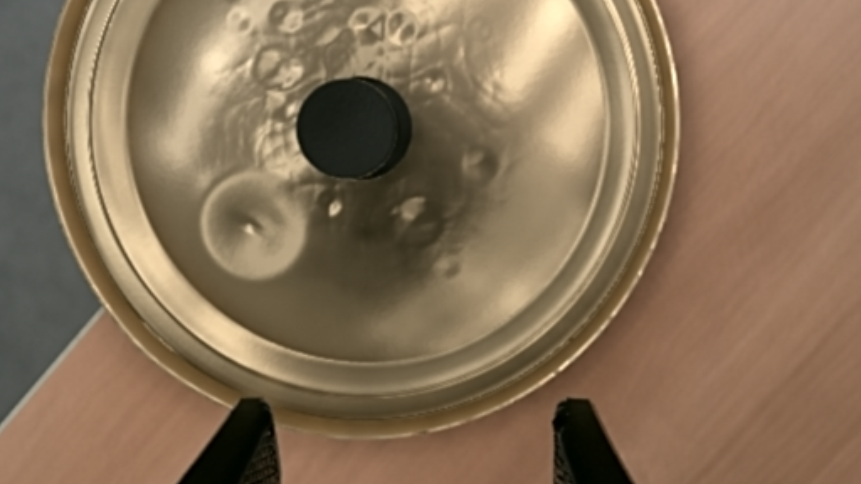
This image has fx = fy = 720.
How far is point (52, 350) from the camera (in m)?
0.948
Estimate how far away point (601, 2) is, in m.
0.193
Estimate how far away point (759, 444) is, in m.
0.205
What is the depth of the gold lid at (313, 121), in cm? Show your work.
Physical size ≈ 17.3 cm
Edge pixels: (42, 121), (678, 121)
Apparent size = 678 − 42 = 636 px
Depth = focal length × physical size / apparent size = 720 × 17.3 / 636 = 19.6 cm
